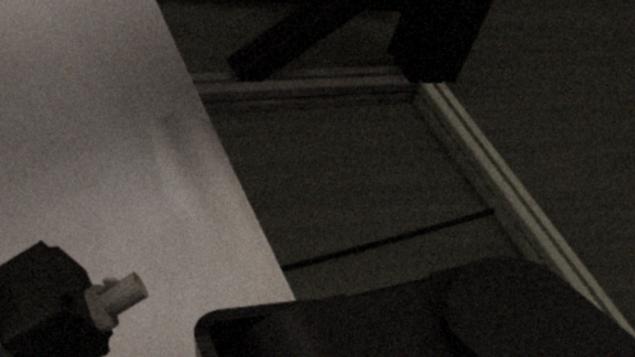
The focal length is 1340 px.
Between point column 283, row 335 and point column 127, row 170, the lens is nearest to point column 283, row 335.
Between point column 19, row 198 and point column 441, row 329, the lens is nearest to point column 441, row 329.
Between point column 78, row 303 and point column 53, row 232, the lens is nearest to point column 78, row 303.
Looking through the camera, point column 202, row 256 is about 0.588 m away.
The real-world distance between point column 78, row 303 and point column 441, row 329 is approximately 0.132 m.
A straight line from point column 19, row 198 to point column 283, row 335 would be 0.202 m long.
